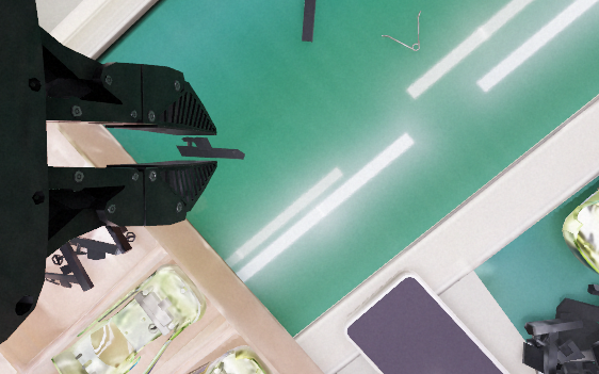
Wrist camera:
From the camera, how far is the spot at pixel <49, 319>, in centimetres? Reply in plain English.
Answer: In camera coordinates, the spot at pixel <49, 319> has a depth of 29.7 cm.
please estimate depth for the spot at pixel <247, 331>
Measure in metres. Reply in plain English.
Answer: Looking through the camera, the spot at pixel <247, 331> is about 0.240 m away.
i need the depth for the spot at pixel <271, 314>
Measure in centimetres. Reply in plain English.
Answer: The spot at pixel <271, 314> has a depth from the camera of 27.8 cm.
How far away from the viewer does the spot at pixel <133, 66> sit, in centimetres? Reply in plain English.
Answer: Along the camera's viewing axis, the spot at pixel <133, 66> is 12.3 cm out.
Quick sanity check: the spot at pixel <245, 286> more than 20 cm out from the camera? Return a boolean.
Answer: True
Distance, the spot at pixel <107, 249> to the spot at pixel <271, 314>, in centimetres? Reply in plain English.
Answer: The spot at pixel <107, 249> and the spot at pixel <271, 314> are 15.0 cm apart.
